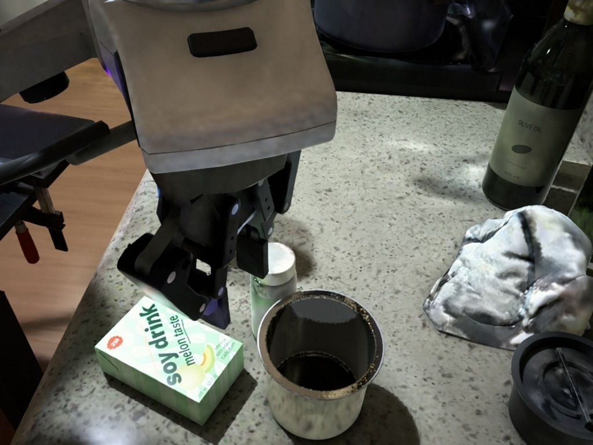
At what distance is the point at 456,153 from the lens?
784 mm

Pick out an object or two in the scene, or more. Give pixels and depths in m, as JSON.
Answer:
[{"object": "steel cup", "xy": [307, 331], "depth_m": 0.497}, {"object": "green juice box", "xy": [142, 345], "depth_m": 0.476}, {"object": "dark bottle", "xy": [543, 102], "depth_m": 0.592}]

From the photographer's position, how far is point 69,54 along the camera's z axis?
9.48 inches

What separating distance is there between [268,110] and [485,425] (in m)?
0.408

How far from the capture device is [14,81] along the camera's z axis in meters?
0.229

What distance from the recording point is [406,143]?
0.798 meters

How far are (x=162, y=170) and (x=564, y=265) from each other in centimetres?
47.2

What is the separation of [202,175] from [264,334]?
0.223 metres

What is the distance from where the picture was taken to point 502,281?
552mm

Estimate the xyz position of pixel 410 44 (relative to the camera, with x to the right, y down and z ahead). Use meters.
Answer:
(0.181, -0.281, 0.875)

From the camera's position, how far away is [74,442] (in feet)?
1.470

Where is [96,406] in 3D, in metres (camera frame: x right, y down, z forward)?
(-0.171, 0.157, 0.473)

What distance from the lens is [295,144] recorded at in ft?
0.582

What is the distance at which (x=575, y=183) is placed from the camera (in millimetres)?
743

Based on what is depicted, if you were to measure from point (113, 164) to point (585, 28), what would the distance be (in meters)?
1.911

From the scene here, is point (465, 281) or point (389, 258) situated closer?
point (465, 281)

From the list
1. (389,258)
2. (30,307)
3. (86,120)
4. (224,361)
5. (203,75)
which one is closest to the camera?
(203,75)

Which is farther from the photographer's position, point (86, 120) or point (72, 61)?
point (86, 120)
